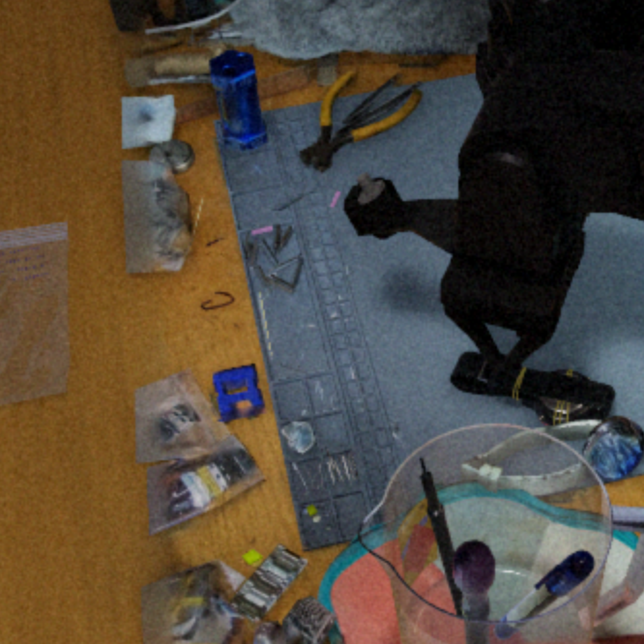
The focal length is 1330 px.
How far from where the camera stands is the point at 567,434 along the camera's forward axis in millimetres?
887

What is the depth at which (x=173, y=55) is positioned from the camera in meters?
1.176

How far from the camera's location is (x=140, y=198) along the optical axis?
1075 millimetres

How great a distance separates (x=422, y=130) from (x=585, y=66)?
1.463 feet

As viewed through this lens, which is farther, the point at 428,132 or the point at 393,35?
the point at 393,35

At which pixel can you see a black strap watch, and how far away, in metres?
[585, 403], 0.885 metres

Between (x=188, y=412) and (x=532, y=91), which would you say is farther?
(x=188, y=412)

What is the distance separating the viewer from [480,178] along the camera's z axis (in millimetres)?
696

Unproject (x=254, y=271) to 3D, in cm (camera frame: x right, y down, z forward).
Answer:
(-5.1, -3.9, 102.8)

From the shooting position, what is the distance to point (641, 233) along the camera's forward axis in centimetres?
101.4

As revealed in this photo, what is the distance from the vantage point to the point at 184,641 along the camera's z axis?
2.692 ft

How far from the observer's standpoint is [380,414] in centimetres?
92.5

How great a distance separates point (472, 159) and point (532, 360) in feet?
0.903

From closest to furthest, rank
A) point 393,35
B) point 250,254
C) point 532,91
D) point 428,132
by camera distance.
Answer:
point 532,91 → point 250,254 → point 428,132 → point 393,35

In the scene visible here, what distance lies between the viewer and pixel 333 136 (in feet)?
3.629

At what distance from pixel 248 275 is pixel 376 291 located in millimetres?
101

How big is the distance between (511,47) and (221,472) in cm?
34.8

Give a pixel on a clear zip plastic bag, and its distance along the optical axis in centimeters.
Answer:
(35,320), 99.8 centimeters

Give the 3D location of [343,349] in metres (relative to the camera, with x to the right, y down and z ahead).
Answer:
(0.016, 0.020, 0.966)
